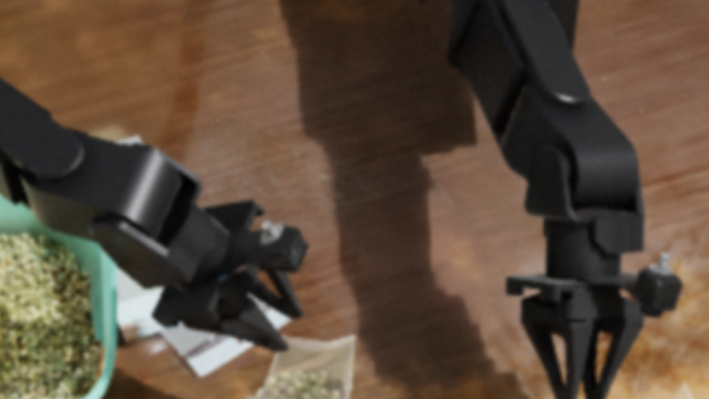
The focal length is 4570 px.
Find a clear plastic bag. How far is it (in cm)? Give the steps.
Position in the image: (311, 395)
Endpoints: (266, 378), (351, 378)
Apparent span = 351 - 266 = 85 px
Real span ≈ 6.6 cm
Distance = focal length * real span / apparent span = 4570 * 6.6 / 85 = 354.8 cm
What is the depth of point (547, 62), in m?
3.48
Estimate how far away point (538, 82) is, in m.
3.45
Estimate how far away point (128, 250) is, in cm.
338.2
